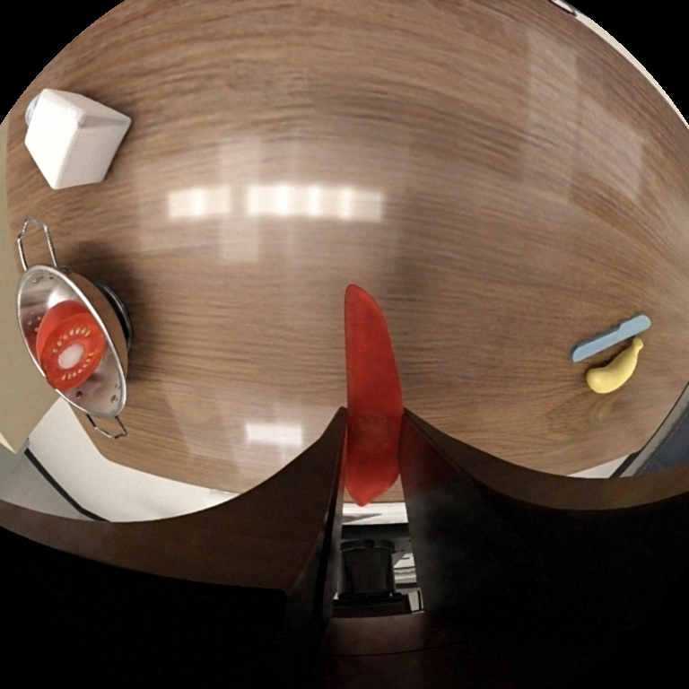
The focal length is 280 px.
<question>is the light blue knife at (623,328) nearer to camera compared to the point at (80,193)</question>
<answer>nope</answer>
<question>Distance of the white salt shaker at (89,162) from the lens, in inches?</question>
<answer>approximately 2.7 inches</answer>
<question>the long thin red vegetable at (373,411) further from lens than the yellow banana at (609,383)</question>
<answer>nope</answer>
